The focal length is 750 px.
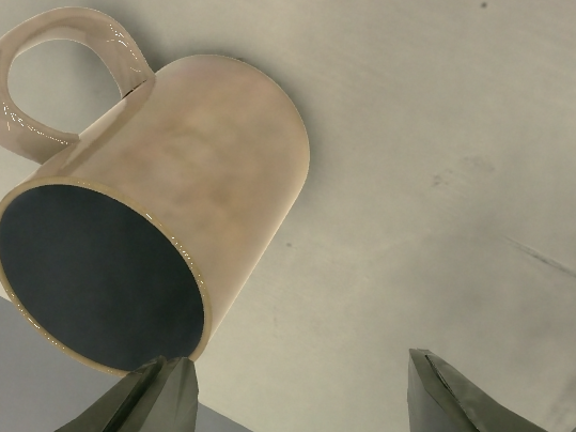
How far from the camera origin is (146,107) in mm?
282

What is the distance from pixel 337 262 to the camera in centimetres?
37.3

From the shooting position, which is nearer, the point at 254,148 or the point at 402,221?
the point at 254,148

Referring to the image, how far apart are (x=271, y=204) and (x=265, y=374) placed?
17.0 centimetres

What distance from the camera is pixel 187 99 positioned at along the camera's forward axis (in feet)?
0.945

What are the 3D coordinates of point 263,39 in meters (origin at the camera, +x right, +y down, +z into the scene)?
(-0.011, -0.076, 0.321)

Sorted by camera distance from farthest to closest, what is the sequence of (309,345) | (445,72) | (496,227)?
(309,345) > (496,227) > (445,72)

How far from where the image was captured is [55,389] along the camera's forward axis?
1.725 feet

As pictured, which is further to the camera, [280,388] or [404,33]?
[280,388]

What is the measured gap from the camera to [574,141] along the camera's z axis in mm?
301

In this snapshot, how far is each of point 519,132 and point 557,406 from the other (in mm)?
153

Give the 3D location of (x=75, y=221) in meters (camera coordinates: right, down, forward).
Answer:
(-0.089, 0.002, 0.314)

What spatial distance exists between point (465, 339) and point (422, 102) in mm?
128

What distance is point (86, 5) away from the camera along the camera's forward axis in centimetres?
34.1

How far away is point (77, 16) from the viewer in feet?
0.971

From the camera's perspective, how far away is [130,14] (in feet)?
1.102

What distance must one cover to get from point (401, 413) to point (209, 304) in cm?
20.5

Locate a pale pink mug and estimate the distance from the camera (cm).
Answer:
(162, 274), 33.1 cm
